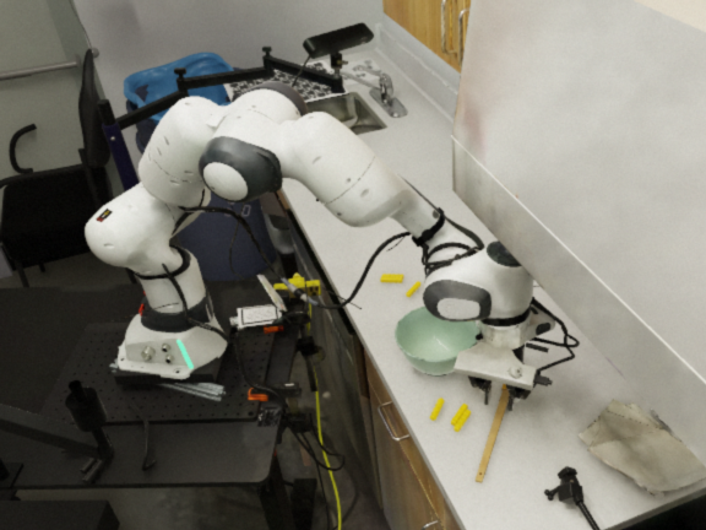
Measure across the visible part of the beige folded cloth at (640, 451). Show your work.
Actual span ~ 18.4 cm
Edge pixels: (599, 416), (681, 486)
Apparent span = sqrt((681 - 599)**2 + (486 - 416)**2) = 108 px
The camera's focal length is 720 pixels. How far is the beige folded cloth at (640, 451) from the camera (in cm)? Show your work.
Depth = focal length * actual span / apparent span = 720 * 18.4 / 108 = 122.7 cm
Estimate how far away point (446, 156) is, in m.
2.15
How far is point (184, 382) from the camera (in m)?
1.46
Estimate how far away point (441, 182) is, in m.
2.04
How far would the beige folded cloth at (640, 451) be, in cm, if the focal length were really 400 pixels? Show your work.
Depth = focal length * actual span / apparent span = 400 * 18.4 / 108 = 68.1 cm
